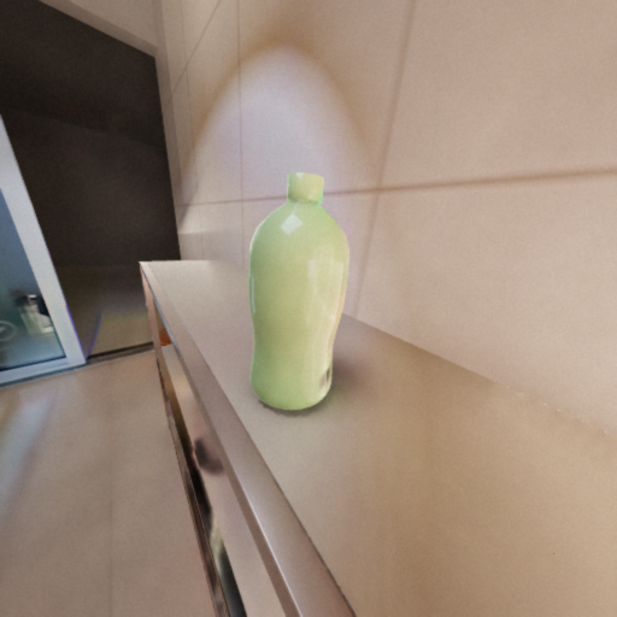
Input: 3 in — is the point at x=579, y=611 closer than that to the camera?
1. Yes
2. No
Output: 2
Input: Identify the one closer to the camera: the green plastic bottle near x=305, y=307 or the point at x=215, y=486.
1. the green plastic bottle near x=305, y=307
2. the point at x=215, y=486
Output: 1
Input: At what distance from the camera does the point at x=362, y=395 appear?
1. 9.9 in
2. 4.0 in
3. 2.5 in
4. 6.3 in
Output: 1
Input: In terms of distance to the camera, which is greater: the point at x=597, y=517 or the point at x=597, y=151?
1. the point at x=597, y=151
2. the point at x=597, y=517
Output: 1
